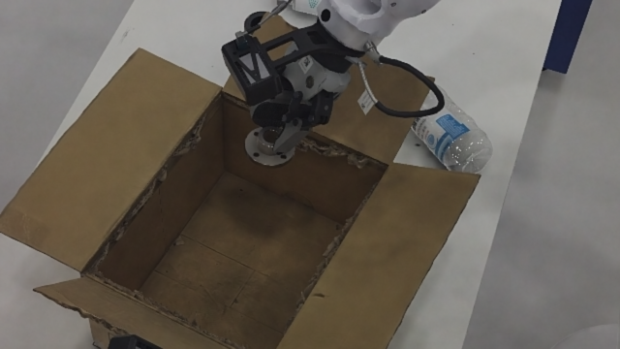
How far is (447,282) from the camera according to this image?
1499 millimetres

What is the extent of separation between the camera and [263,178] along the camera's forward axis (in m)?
1.546

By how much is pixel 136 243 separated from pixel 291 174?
228mm

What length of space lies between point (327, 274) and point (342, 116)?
0.216m

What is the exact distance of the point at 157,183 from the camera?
1385 mm

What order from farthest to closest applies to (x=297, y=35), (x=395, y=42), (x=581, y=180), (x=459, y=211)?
(x=581, y=180) → (x=395, y=42) → (x=459, y=211) → (x=297, y=35)

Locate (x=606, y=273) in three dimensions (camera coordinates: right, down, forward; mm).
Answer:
(585, 196, 2366)

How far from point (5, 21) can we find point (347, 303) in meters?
1.642

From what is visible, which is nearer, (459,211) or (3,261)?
(459,211)

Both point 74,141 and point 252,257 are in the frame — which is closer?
point 74,141

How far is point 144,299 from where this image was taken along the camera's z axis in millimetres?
1279

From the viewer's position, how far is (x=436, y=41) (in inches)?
68.56

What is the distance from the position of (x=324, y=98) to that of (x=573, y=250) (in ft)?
4.130

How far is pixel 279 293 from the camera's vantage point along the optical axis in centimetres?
147.0

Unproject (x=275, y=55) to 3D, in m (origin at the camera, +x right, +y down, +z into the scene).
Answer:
(-0.042, -0.144, 1.455)

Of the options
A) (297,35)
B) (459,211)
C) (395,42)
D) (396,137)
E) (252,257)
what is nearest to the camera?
(297,35)

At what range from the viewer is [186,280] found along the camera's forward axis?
1474 mm

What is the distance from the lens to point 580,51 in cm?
270.2

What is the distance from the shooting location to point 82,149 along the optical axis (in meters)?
1.377

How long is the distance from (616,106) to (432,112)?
4.968 feet

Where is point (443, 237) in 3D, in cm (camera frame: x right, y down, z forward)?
(14.2, 6.7, 128.1)

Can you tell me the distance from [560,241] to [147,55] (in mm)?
1200

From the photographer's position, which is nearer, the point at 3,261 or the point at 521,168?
the point at 3,261
